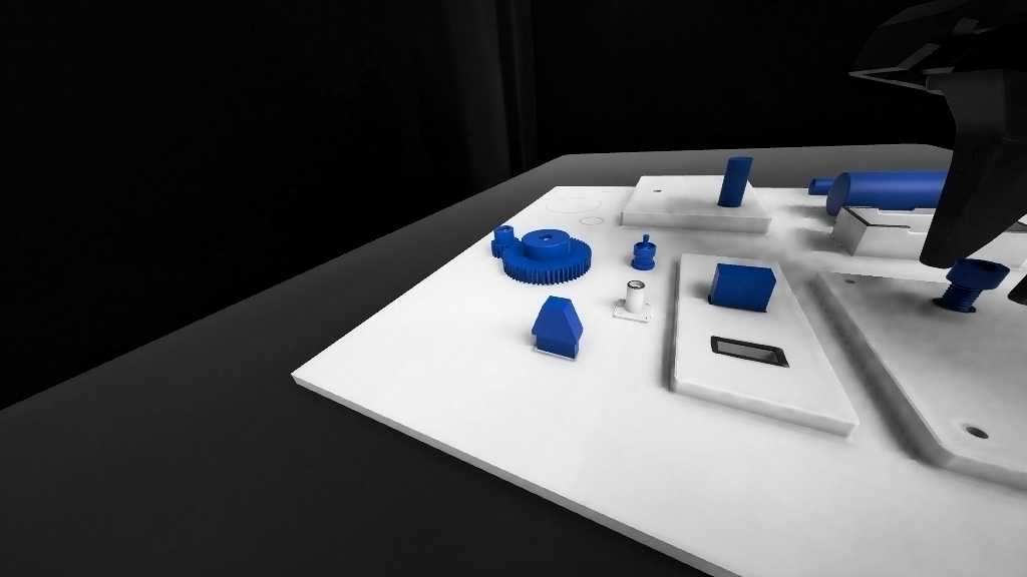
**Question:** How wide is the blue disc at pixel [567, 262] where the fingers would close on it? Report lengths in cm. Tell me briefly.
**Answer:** Approximately 6.0 cm.

